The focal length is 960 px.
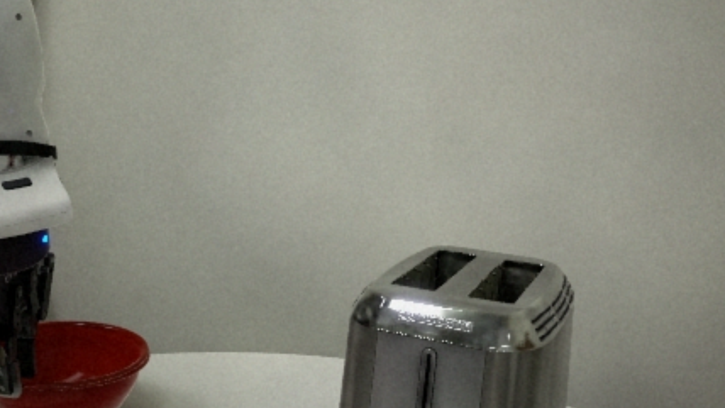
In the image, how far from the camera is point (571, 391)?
1105 mm

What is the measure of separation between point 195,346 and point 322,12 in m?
0.523

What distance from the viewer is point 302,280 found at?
128.3 cm

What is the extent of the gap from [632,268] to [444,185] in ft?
0.788

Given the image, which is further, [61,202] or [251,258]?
[251,258]

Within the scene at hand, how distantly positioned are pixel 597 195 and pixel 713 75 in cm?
17.7

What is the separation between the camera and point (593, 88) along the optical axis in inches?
41.25

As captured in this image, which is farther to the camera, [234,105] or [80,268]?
[80,268]

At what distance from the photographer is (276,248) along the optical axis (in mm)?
1298

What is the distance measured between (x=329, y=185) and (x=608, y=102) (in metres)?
0.380

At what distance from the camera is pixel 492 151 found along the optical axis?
1.119 m

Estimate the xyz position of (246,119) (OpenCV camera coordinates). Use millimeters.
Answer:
(-158, -116, 1299)

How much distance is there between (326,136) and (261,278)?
227 millimetres

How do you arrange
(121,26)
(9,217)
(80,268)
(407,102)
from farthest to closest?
(80,268) → (121,26) → (407,102) → (9,217)

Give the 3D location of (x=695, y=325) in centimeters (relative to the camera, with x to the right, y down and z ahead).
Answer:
(35.2, 12.9, 102.4)

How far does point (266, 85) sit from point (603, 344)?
0.544 metres

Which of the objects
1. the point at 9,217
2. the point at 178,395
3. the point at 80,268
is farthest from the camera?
the point at 80,268

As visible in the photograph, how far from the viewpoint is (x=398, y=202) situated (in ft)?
3.910

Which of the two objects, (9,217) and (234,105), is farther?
(234,105)

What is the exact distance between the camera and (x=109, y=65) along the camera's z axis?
142.1 cm

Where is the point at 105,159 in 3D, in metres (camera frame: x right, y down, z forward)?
(-0.391, -0.067, 1.447)

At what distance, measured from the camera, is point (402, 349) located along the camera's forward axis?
26.96 inches

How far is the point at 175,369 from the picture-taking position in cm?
104.4
